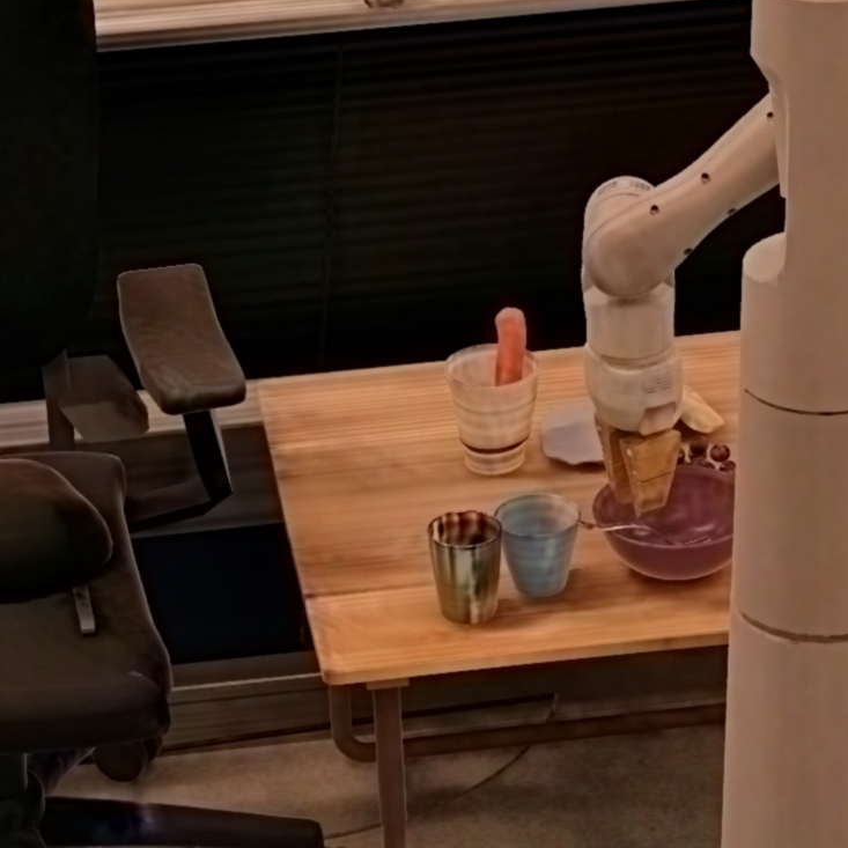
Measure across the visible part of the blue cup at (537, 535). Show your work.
Real size ≈ 10.0 cm
Edge pixels: (537, 493), (537, 596)
Apparent size = 596 − 493 = 103 px
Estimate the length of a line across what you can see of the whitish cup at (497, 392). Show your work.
Real size ≈ 12.9 cm
Edge pixels: (486, 343), (515, 469)
Apparent size = √((515 − 486)² + (469 − 343)²) = 129 px
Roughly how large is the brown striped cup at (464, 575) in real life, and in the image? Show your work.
Real size ≈ 10.8 cm
Edge pixels: (464, 510), (464, 624)
Apparent size = 624 − 510 = 114 px
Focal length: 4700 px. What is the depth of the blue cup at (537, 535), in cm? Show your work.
Distance from the camera = focal length × real size / apparent size = 4700 × 10.0 / 103 = 456.3 cm
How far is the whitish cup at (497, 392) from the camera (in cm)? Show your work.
Distance from the camera = focal length × real size / apparent size = 4700 × 12.9 / 129 = 470.0 cm
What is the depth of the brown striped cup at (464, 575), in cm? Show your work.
Distance from the camera = focal length × real size / apparent size = 4700 × 10.8 / 114 = 445.3 cm
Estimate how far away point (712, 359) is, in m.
4.863
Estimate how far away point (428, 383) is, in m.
4.833
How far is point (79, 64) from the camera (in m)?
4.648
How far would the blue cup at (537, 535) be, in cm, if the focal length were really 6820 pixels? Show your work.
Distance from the camera = focal length × real size / apparent size = 6820 × 10.0 / 103 = 662.1 cm
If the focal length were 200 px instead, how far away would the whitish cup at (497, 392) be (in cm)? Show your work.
Distance from the camera = focal length × real size / apparent size = 200 × 12.9 / 129 = 20.0 cm
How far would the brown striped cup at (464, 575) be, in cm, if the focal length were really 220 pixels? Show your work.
Distance from the camera = focal length × real size / apparent size = 220 × 10.8 / 114 = 20.8 cm
